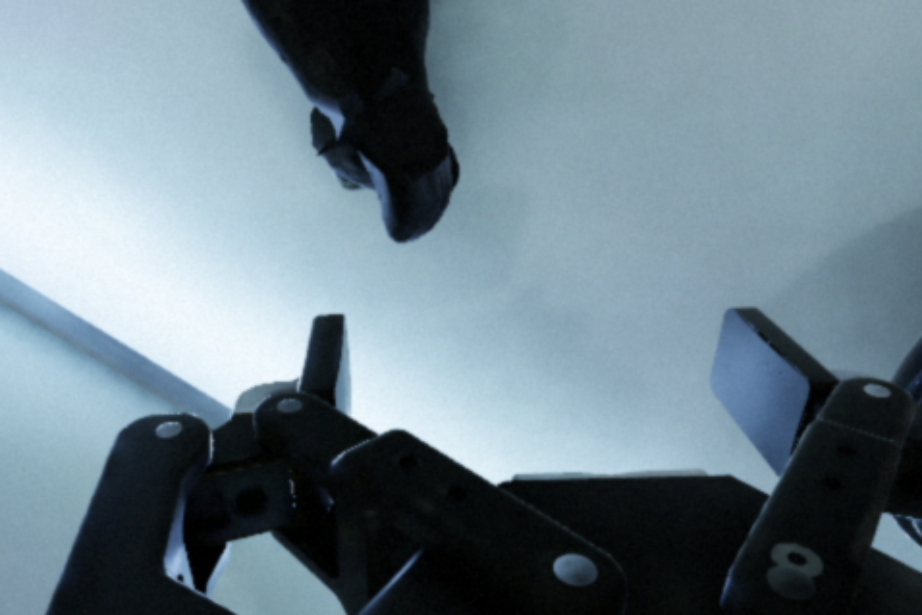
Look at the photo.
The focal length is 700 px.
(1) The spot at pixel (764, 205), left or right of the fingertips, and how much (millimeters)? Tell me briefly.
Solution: Should be 102 millimeters right.
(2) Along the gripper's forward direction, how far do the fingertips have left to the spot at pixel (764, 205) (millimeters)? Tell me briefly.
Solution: About 92 millimeters along the axis.
